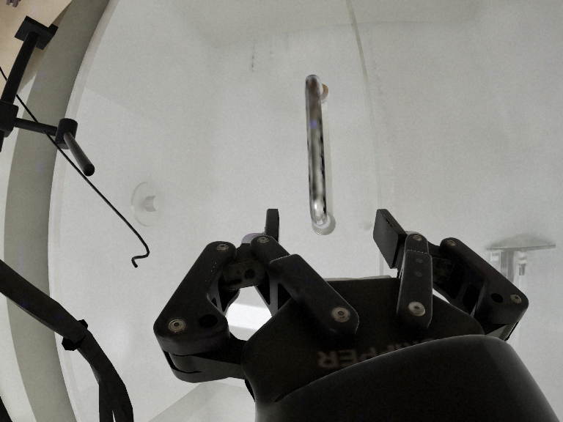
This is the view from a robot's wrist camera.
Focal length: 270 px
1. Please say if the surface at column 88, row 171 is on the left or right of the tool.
left
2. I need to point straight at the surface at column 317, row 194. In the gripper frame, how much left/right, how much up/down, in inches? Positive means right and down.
[0.5, 1.4]
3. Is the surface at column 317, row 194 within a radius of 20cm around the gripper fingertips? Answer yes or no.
Yes
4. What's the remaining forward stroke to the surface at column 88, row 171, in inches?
4.0
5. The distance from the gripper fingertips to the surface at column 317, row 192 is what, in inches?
5.8
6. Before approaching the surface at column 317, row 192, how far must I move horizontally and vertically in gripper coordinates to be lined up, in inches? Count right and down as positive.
[0.6, 1.3]
